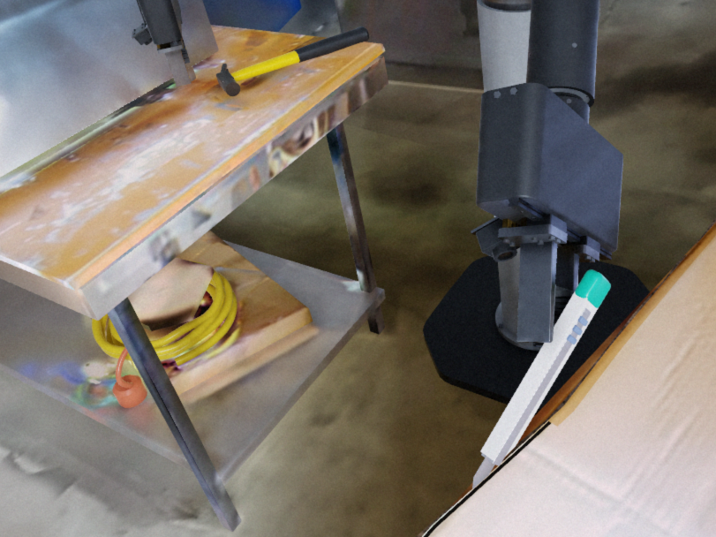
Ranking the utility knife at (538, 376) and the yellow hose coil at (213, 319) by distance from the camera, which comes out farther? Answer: The yellow hose coil, I'd say.
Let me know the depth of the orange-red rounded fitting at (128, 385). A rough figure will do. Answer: I'd say 64 inches.
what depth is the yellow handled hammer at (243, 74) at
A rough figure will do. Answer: About 55 inches.
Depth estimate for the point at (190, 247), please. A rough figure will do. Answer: It's 80 inches away.
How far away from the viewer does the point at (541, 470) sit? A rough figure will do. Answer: I'd say 19 inches.
